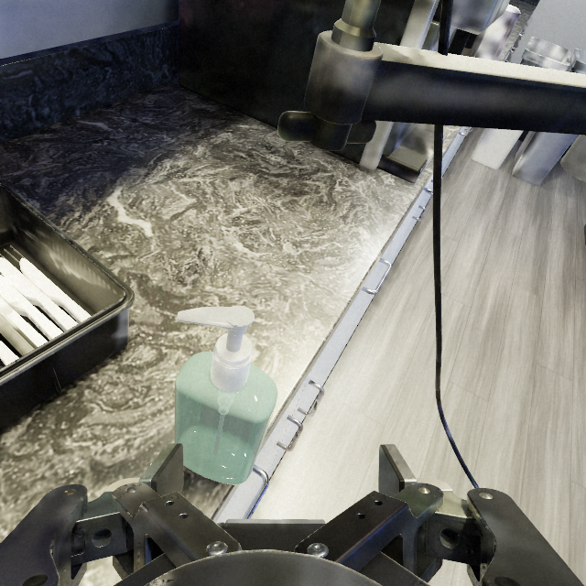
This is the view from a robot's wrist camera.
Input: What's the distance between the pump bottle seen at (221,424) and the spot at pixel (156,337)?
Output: 0.205 m
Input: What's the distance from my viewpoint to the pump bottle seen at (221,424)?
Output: 0.303 m
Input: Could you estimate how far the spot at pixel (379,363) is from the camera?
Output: 1.570 m
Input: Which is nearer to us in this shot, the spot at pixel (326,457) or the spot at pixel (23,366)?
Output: the spot at pixel (23,366)
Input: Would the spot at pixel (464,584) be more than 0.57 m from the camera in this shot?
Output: yes
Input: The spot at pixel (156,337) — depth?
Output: 0.476 m
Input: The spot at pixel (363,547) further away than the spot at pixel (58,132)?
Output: no
